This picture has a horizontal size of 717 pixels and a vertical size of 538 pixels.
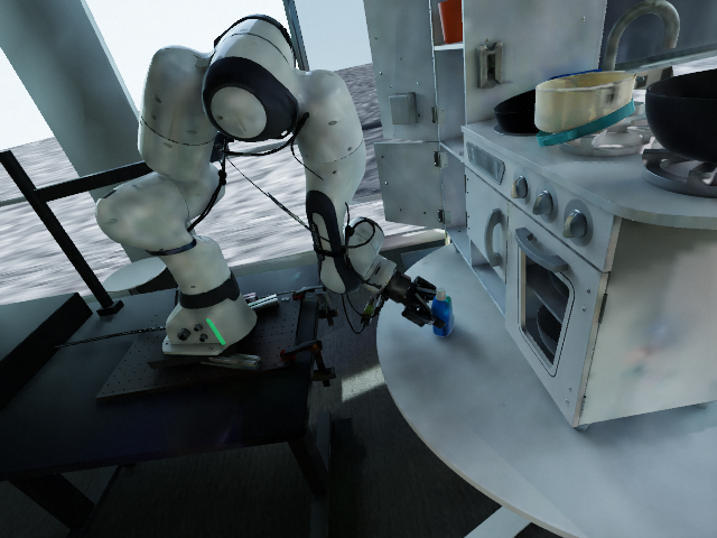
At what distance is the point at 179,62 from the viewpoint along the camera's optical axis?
47.6 cm

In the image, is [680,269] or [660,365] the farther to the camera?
[660,365]

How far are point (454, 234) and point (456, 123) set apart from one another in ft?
1.099

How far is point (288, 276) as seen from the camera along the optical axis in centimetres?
112.9

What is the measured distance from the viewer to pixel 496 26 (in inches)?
27.74

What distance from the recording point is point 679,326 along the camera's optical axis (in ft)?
1.553

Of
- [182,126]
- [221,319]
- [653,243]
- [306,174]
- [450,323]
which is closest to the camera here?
[653,243]

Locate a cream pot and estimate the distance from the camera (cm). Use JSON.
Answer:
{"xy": [577, 94], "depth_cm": 47.9}

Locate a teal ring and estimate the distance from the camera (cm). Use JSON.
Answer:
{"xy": [553, 140], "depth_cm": 51.1}

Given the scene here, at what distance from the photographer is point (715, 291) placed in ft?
1.465

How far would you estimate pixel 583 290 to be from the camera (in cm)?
46.4

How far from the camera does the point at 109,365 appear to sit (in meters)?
0.912

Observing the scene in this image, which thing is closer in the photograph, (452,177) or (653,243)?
(653,243)

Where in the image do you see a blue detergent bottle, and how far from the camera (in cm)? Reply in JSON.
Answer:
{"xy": [437, 309], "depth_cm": 84.3}

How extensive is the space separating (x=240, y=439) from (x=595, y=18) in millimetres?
1069

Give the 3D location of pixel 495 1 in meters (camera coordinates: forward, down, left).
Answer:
(0.684, -0.512, -0.263)

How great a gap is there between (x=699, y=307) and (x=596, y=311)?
0.457ft

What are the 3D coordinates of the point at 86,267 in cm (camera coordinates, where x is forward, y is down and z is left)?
(105.4, -0.5, 80.3)

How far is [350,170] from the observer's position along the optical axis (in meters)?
0.586

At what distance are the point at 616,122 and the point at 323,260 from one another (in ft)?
1.662
